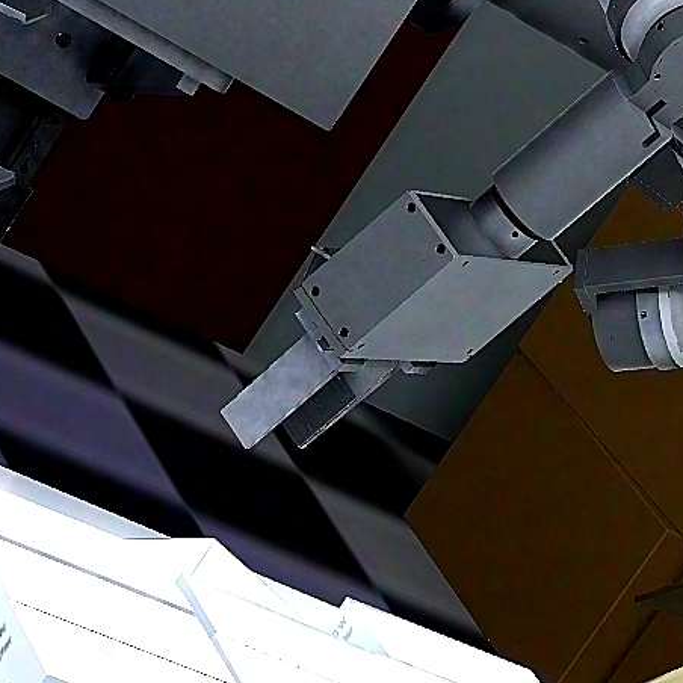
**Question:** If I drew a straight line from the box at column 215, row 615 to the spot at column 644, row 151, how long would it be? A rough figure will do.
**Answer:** ~63 cm

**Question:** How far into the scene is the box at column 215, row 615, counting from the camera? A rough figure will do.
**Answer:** ~132 cm

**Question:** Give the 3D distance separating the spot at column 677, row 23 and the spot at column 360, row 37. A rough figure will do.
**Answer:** ~41 cm

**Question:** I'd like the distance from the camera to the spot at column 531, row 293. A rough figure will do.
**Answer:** ~199 cm

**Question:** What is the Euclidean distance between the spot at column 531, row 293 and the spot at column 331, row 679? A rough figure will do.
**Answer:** ~68 cm

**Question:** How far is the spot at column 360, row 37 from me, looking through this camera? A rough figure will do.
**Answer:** ~224 cm

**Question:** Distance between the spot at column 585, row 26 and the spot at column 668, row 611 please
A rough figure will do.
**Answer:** ~44 cm

